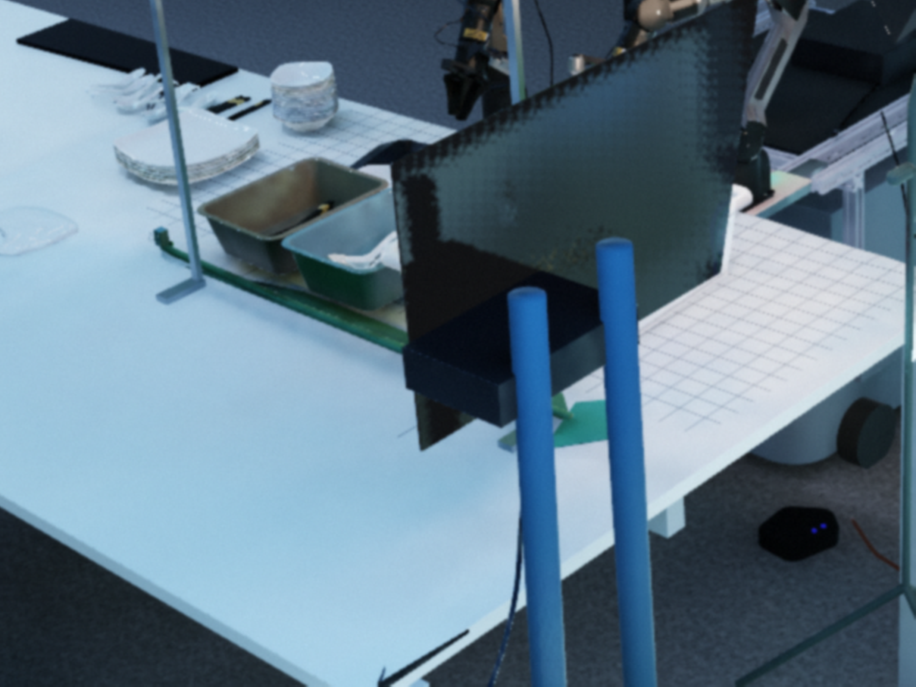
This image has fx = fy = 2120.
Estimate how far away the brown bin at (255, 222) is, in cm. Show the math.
Actual size: about 31.5 cm
Edges: (222, 248), (380, 178)
Size in the image = sqrt((380 - 222)^2 + (248 - 178)^2) = 173 px
Depth = focal length * actual size / size in the image = 2120 * 31.5 / 173 = 386.0 cm
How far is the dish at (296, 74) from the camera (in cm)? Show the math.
Actual size: about 12.3 cm
Edges: (270, 75), (330, 75)
Size in the image = 330 - 270 = 60 px
Depth = focal length * actual size / size in the image = 2120 * 12.3 / 60 = 434.6 cm
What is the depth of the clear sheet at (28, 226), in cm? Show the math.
Actual size: about 13.2 cm
Edges: (1, 234), (68, 216)
Size in the image = sqrt((68 - 1)^2 + (234 - 216)^2) = 69 px
Depth = focal length * actual size / size in the image = 2120 * 13.2 / 69 = 405.6 cm
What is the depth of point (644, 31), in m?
3.609
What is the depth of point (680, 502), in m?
3.110
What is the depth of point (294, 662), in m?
2.739
